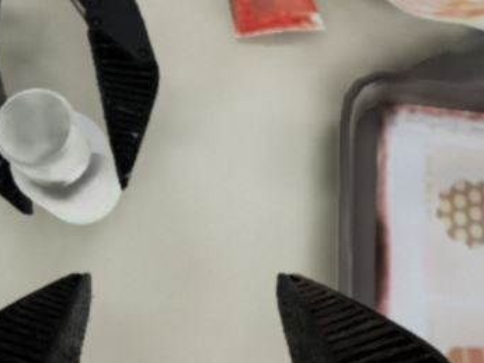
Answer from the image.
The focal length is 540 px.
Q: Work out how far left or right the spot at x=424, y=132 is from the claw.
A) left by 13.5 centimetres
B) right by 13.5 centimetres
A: B
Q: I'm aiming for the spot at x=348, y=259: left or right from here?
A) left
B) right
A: B
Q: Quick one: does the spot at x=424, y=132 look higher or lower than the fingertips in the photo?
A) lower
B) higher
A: B
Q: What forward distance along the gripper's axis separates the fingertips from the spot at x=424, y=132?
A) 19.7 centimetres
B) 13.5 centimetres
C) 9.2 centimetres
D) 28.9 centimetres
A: B
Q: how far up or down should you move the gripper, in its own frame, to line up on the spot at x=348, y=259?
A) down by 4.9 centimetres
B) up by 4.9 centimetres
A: A
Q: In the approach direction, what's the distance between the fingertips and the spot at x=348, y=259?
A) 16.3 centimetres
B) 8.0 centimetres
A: B
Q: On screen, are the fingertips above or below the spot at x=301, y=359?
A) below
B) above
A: B
